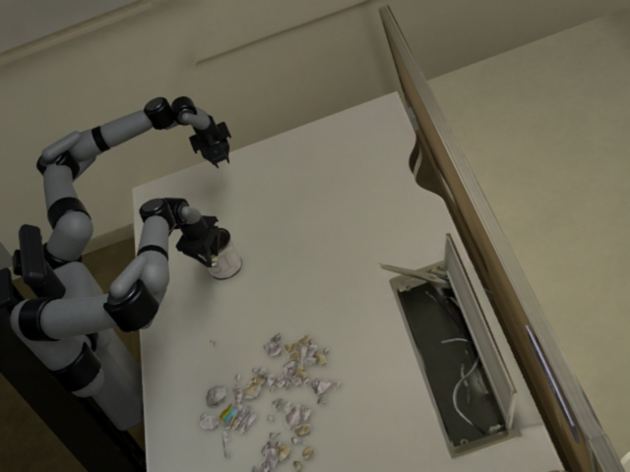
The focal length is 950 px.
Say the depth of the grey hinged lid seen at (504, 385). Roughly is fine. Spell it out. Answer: one hundred eighty-two centimetres
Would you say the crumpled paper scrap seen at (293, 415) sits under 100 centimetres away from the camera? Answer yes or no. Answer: no
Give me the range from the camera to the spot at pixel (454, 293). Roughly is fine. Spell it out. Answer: two hundred eleven centimetres
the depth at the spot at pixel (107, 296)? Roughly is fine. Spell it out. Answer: one hundred seventy-nine centimetres
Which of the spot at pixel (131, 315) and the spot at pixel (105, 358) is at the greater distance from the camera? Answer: the spot at pixel (105, 358)
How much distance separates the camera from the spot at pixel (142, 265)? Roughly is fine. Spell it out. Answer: one hundred eighty-one centimetres
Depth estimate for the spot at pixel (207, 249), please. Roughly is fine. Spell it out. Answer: two hundred fifteen centimetres
